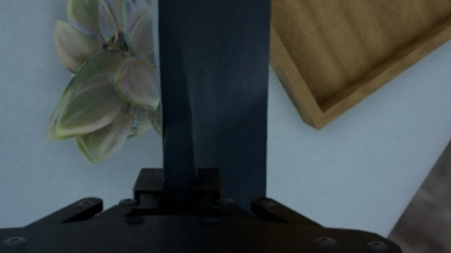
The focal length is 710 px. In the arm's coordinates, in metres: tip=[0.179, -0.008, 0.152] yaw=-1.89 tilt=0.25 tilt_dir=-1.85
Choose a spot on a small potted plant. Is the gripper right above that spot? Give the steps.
Small potted plant: at (122, 78)
Spot straight below the gripper: (108, 92)
Gap right in the image ≈ 0.008 m
Gap up in the image ≈ 0.008 m
Image right, in the arm's axes = (cos(yaw), sin(yaw)) = (cos(-1.89), sin(-1.89)) = (-0.314, -0.949)
Image up, in the arm's axes = (-sin(yaw), cos(yaw)) = (0.949, -0.314)
Move = gap right × image right + gap up × image up = 0.008 × (-0.314, -0.949) + 0.008 × (0.949, -0.314) = (0.005, -0.010) m
Goal = tip + move = (0.179, -0.008) + (0.005, -0.010) = (0.184, -0.018) m
Distance to move = √(0.005² + (-0.010)²) = 0.011 m
Lined up (within 0.02 m)? 0.011 < 0.02, so yes
